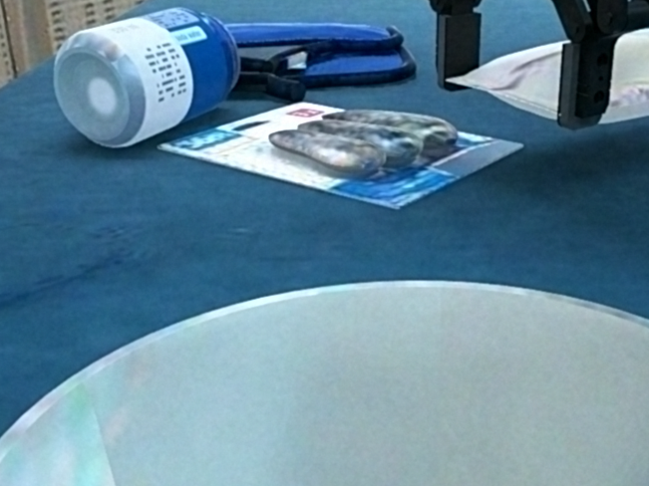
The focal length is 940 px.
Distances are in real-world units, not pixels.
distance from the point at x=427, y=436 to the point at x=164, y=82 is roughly four hundred thirty-eight millimetres
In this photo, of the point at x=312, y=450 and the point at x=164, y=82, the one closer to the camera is the point at x=312, y=450.
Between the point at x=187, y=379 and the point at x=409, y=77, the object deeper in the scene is the point at x=409, y=77.
